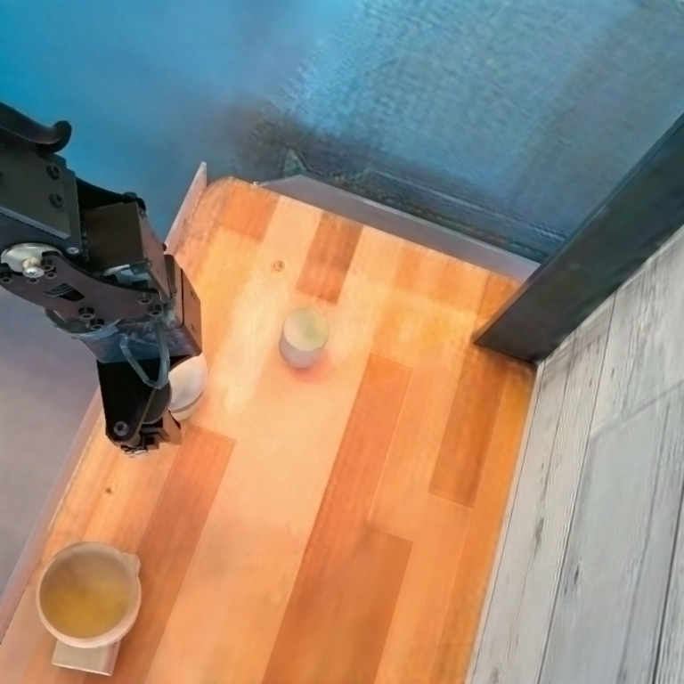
Tell me if the small cylinder at (298, 334) is nearer to the camera than 40 inches. Reply YES or NO.
=> YES
With the spot at (175, 423) as zero, what's the depth of the spot at (394, 341), in inches? A rough figure will do. Number only.
=> 6
What's the distance to the spot at (196, 318) from the camera position, in inches? A rough figure will do. Number only.
=> 16
Roughly how far is the small cylinder at (298, 334) from the spot at (153, 451) in the actual scene, in inches? A rough figure will do. Number only.
=> 4
what is distance of the spot at (153, 451) to the camera
(in inches) A rough figure will do. Number only.
=> 21
Which would the camera see as farther away: the spot at (111, 158) or the spot at (83, 199)?
=> spot at (111, 158)
